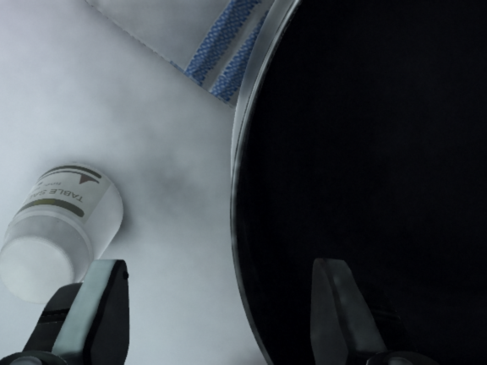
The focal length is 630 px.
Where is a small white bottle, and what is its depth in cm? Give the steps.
Position in the image: (84, 203)
Endpoints: (28, 192), (109, 243)
Size in pixels = sqrt((109 - 28)**2 + (243 - 192)**2) = 96 px
True size ~ 4.1 cm
Depth = focal length * true size / size in pixels = 630 * 4.1 / 96 = 26.9 cm
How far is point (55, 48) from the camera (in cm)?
27.8
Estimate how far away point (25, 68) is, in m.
0.282
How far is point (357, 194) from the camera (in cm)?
29.0
